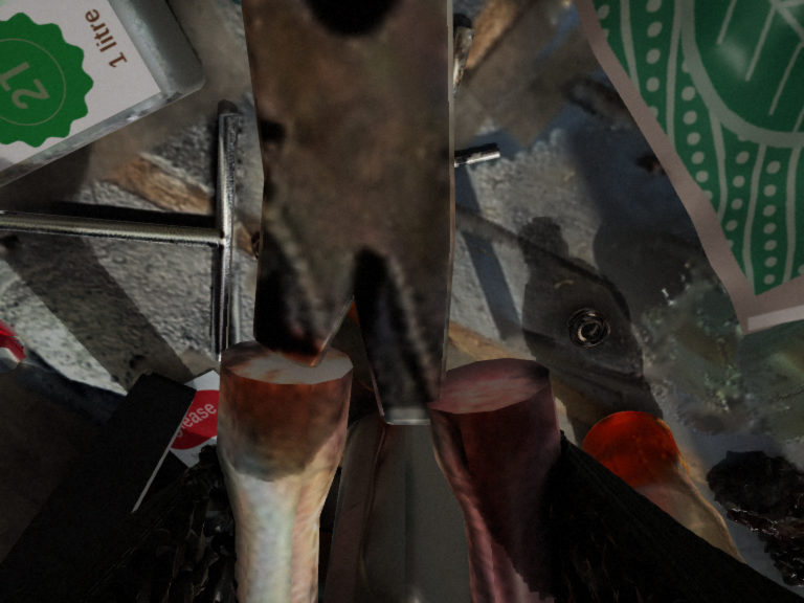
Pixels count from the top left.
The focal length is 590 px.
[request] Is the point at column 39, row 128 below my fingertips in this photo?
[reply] no
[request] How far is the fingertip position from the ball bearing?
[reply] 14.0 inches
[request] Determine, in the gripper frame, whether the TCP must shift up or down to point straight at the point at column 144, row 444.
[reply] down
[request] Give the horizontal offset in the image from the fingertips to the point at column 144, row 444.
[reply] 6.5 inches to the left
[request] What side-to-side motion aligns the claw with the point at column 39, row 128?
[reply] 7.5 inches to the left
